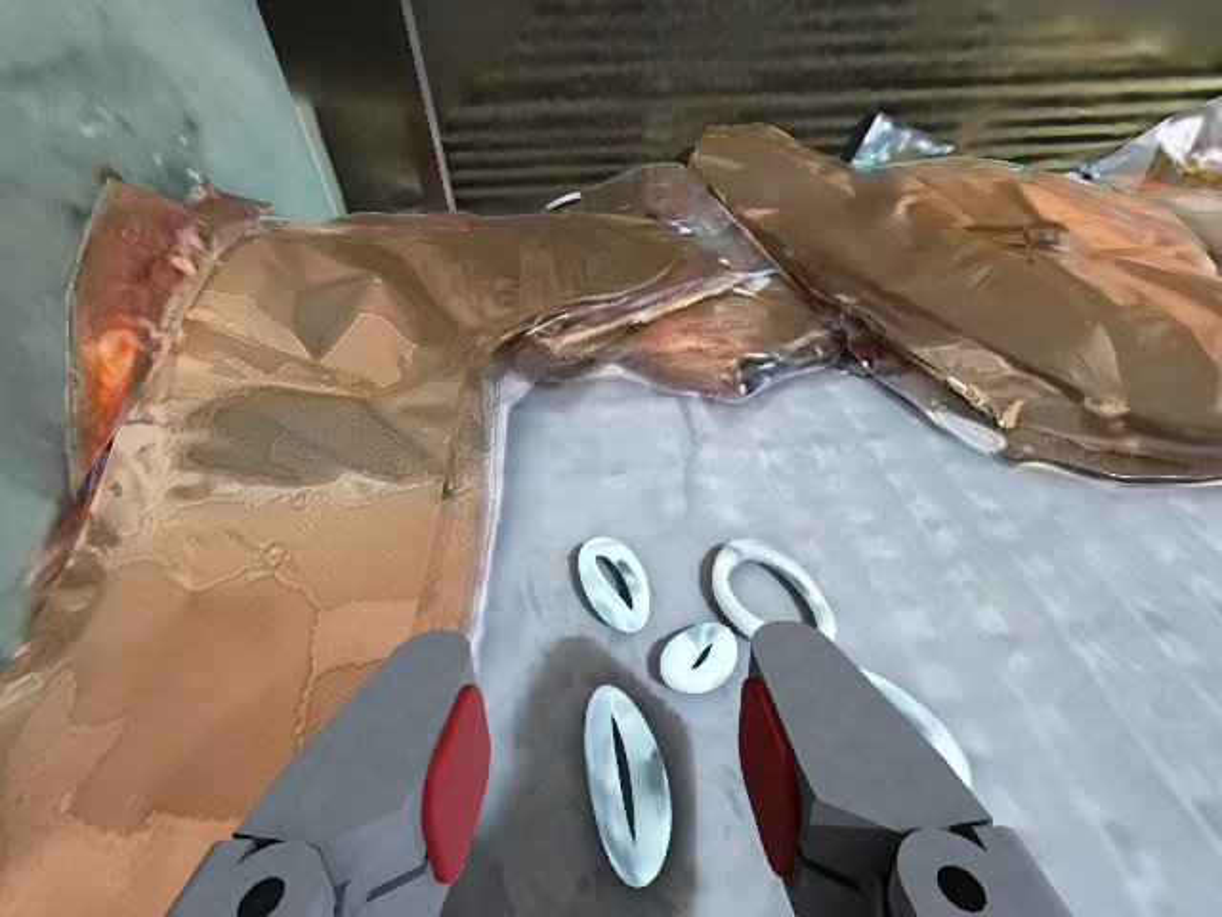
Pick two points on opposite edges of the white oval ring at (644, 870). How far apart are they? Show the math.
Real size ≈ 2.2 cm
Edges: (590, 792), (666, 777)
Size in the image = √((666 - 590)² + (792 - 777)²) = 77 px
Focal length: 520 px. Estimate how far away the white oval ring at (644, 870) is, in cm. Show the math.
Distance = focal length · real size / size in the image = 520 · 2.2 / 77 = 14.9 cm
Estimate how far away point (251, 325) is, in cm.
26.4
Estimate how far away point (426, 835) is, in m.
0.095
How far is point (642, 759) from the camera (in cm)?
15.5
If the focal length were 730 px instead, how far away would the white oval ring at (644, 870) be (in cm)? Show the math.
Distance = focal length · real size / size in the image = 730 · 2.2 / 77 = 20.9 cm
